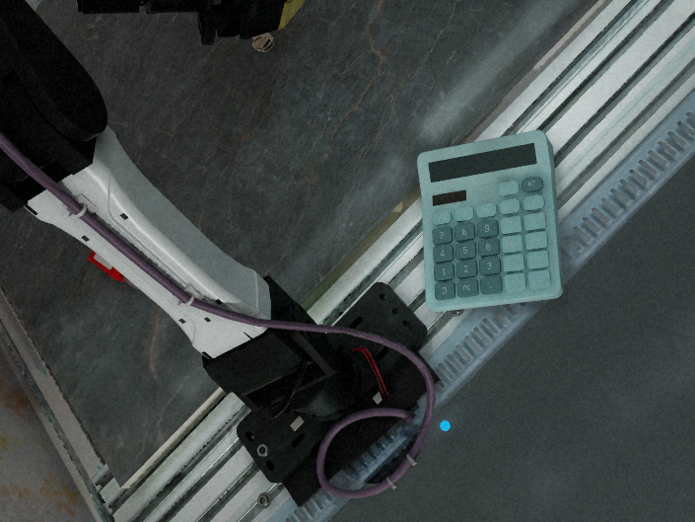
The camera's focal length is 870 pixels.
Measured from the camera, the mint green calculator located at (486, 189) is 30.1in away.
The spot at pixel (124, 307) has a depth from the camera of 36.7in.
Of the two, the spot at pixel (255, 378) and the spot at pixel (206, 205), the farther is the spot at pixel (206, 205).
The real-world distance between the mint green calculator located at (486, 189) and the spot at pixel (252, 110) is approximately 11.5in.
